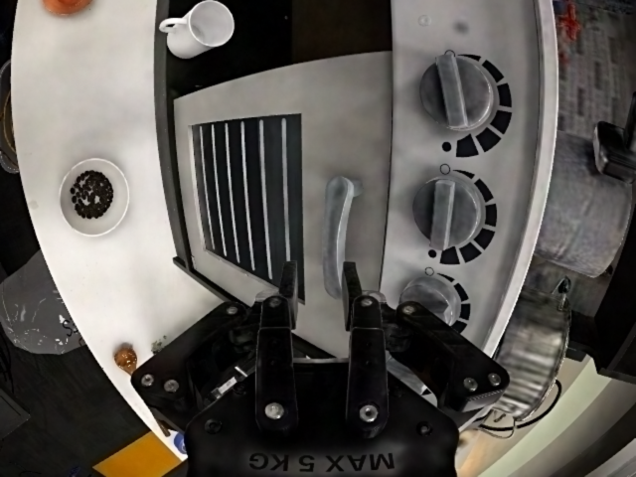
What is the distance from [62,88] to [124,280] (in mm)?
347

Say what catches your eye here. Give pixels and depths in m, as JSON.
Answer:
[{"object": "white mug", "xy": [209, 21], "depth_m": 0.305}, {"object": "brown spoon", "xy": [124, 357], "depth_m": 0.431}, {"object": "hob knob", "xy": [457, 213], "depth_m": 0.146}, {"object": "white bowl", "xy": [115, 215], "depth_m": 0.363}]

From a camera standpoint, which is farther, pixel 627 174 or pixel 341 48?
pixel 341 48

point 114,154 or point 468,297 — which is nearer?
point 468,297

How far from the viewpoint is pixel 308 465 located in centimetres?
5.6

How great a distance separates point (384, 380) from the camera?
7.5 centimetres

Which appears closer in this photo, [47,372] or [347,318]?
[347,318]

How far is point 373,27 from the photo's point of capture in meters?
0.37

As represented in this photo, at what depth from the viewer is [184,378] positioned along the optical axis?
7.8cm

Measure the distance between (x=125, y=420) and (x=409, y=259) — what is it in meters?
2.01

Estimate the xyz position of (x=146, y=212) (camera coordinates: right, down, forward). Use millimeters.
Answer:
(-304, -47, 431)

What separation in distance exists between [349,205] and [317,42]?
1.447ft

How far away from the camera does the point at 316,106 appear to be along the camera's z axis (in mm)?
201

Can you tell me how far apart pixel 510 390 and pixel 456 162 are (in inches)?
6.51

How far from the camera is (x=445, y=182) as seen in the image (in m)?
0.14

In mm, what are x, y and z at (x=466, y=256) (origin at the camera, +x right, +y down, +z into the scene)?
(95, 12, 162)

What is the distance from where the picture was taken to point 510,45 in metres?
0.10

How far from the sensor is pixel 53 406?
820 millimetres
